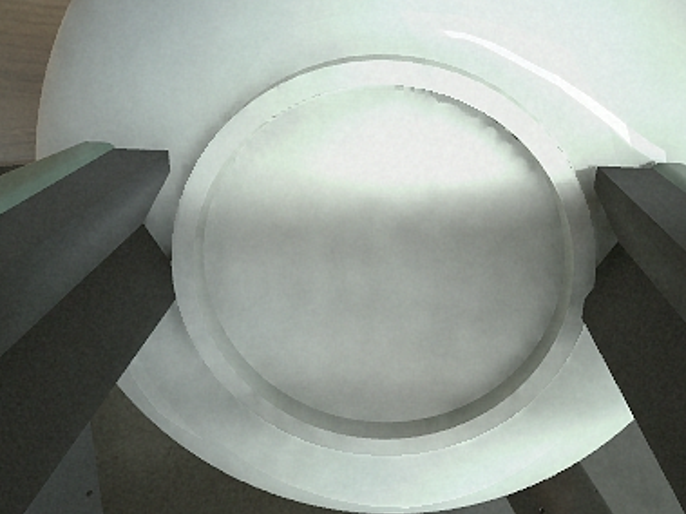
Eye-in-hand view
What is the distance between the camera and the surface at (323, 138)?
[a] 9.6 centimeters [b] 4.6 centimeters [c] 13.7 centimeters [d] 6.7 centimeters
[a] 9.6 centimeters

From where this photo was taken, how far away is the surface at (484, 169)?
[a] 31.6 centimeters [b] 5.2 centimeters [c] 9.5 centimeters [d] 17.3 centimeters
[c] 9.5 centimeters

Not the pixel distance, the real one: how far is the surface at (462, 53) from the surface at (129, 350)?
[a] 3.2 centimeters [b] 1.8 centimeters [c] 5.6 centimeters [d] 1.0 centimeters
[c] 5.6 centimeters

Camera-wise, the surface at (58, 380) or the surface at (279, 366), which is closer?
[a] the surface at (58, 380) [b] the surface at (279, 366)
[a] the surface at (58, 380)

In this picture, how far from the camera is the surface at (462, 53)?
[a] 4.1 centimeters [b] 9.0 centimeters [c] 1.9 centimeters
[b] 9.0 centimeters

What's the depth to the surface at (129, 350)?
[a] 1.9 centimeters [b] 4.1 centimeters [c] 8.5 centimeters
[c] 8.5 centimeters

What is the depth value of the surface at (223, 29)?
[a] 4.4 centimeters [b] 9.3 centimeters [c] 42.2 centimeters [d] 19.8 centimeters
[b] 9.3 centimeters

